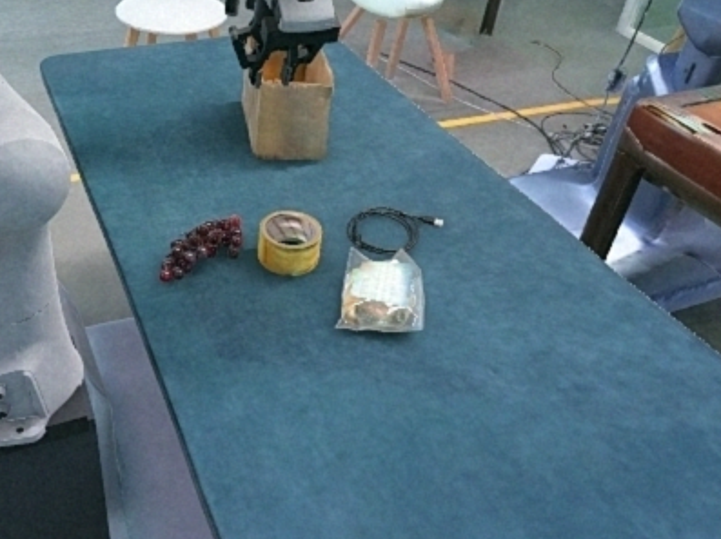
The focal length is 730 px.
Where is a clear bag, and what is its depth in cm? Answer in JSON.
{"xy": [395, 285], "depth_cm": 98.6}
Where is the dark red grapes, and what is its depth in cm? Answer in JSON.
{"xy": [184, 247], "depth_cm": 106.9}
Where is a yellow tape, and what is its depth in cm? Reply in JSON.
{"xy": [304, 233], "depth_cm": 111.1}
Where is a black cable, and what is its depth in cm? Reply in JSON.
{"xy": [440, 222], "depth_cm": 118.1}
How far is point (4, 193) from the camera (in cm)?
56.8
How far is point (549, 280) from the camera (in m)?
1.087
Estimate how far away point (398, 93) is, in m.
1.571
